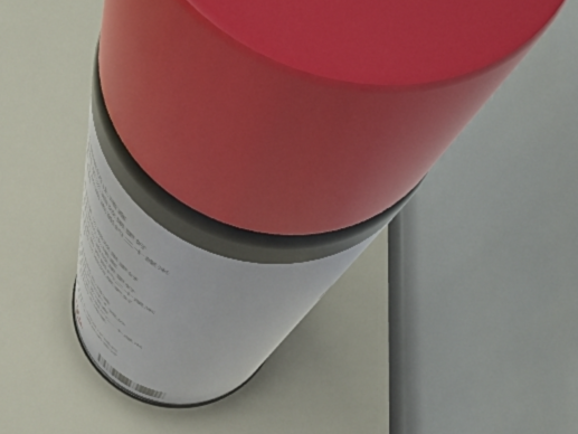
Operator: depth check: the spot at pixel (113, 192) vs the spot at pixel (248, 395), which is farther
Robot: the spot at pixel (248, 395)
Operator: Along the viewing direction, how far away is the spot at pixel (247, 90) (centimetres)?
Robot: 12.3 cm
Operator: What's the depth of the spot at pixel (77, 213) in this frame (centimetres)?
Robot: 31.2 cm
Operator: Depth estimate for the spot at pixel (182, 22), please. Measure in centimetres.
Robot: 12.0 cm
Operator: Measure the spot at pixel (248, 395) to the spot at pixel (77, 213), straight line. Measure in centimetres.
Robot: 8.1 cm
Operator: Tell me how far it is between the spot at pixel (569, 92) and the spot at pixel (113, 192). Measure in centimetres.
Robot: 11.9 cm
